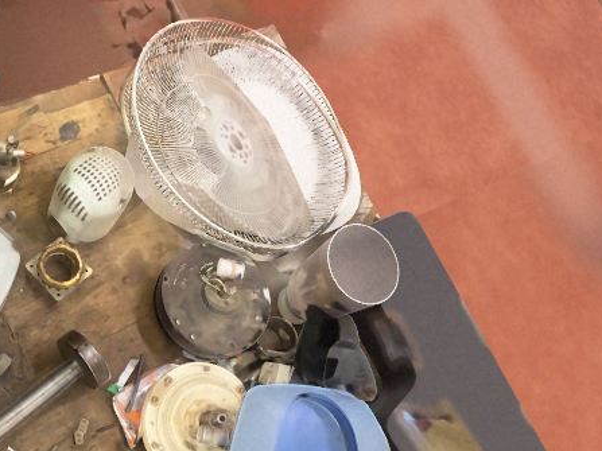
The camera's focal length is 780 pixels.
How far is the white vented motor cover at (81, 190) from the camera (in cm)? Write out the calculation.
Real span ≈ 10.2 cm
Endpoints: (59, 177), (121, 214)
Span in pixels = √((121 − 59)² + (214 − 177)²) = 72 px
Distance = focal length × real span ÷ span in pixels = 780 × 10.2 ÷ 72 = 110.5 cm
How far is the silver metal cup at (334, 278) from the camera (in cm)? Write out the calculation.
Real span ≈ 11.0 cm
Endpoints: (312, 253), (363, 309)
Span in pixels = √((363 − 312)² + (309 − 253)²) = 76 px
Distance = focal length × real span ÷ span in pixels = 780 × 11.0 ÷ 76 = 112.9 cm
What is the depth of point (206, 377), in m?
1.134
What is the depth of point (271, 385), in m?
1.096
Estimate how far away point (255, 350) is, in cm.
119.3
